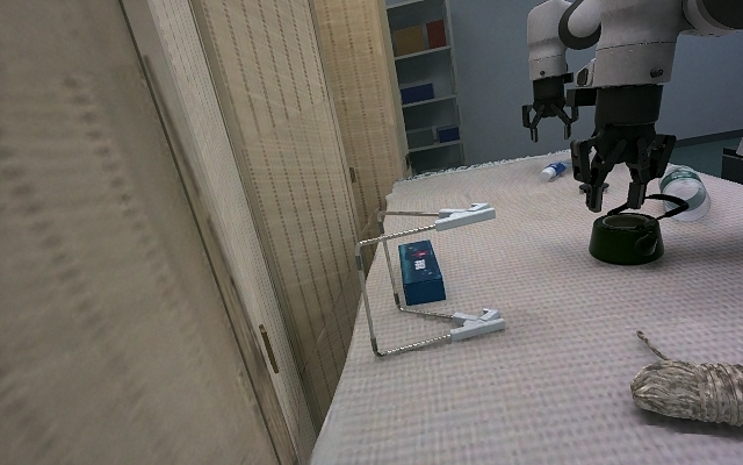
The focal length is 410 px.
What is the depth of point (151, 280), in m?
0.299
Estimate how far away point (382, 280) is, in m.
0.708
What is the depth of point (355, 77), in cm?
149.0
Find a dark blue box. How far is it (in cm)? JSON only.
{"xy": [431, 290], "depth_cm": 59.7}
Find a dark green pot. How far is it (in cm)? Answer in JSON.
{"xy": [639, 234], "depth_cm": 57.2}
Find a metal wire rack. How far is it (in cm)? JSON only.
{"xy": [457, 216], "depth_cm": 45.3}
